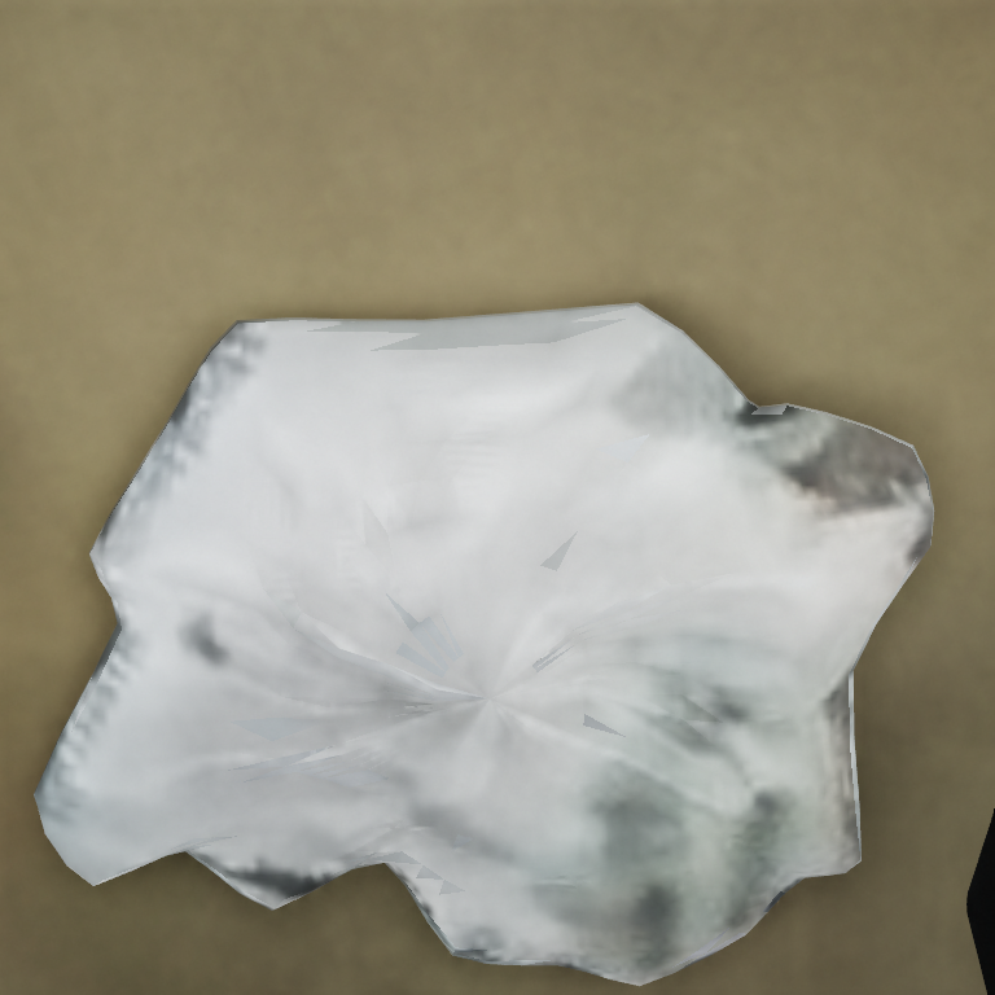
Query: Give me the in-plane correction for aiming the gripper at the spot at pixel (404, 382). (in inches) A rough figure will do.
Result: left by 0 in, then up by 1 in
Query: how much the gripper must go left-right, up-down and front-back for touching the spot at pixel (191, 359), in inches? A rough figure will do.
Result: left by 1 in, then up by 1 in, then forward by 3 in
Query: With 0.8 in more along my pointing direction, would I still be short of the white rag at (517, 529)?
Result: yes
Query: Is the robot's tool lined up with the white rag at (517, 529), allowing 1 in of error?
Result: yes
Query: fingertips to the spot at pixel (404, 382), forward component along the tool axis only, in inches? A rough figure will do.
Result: 2 in
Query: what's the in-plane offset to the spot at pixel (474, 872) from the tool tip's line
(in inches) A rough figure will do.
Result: right by 0 in, then down by 1 in
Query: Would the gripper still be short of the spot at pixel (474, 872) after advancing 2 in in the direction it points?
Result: no
